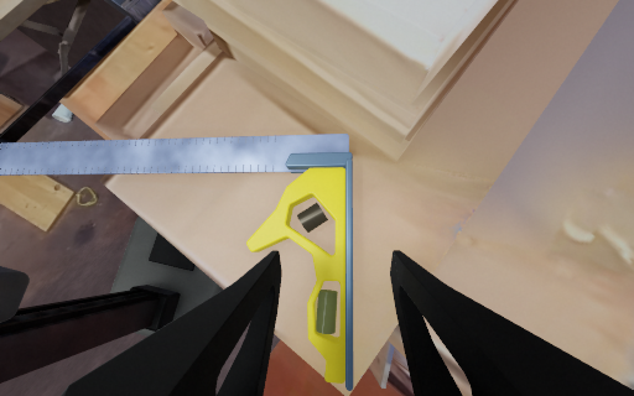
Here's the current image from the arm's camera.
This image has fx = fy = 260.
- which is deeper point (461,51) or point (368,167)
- In this photo, of point (461,51) and point (368,167), the more distant one is point (368,167).
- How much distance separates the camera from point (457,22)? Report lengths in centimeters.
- The distance between the lens and point (457,22) is 7.8 centimeters.
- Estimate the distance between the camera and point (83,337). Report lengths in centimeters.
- Judging by eye, point (83,337) is 67.6 centimeters from the camera.
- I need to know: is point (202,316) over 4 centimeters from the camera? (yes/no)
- Yes.
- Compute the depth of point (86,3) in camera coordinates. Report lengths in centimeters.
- The z-distance from the camera to point (86,3) is 131.8 centimeters.
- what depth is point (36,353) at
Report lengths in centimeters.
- Along the camera's viewing axis, point (36,353) is 57.0 centimeters out.
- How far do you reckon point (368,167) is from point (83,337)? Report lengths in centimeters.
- Straight-line distance, point (368,167) to point (83,337): 90.4 centimeters.
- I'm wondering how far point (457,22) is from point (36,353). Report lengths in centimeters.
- The segment joining point (36,353) and point (457,22) has a length of 91.2 centimeters.
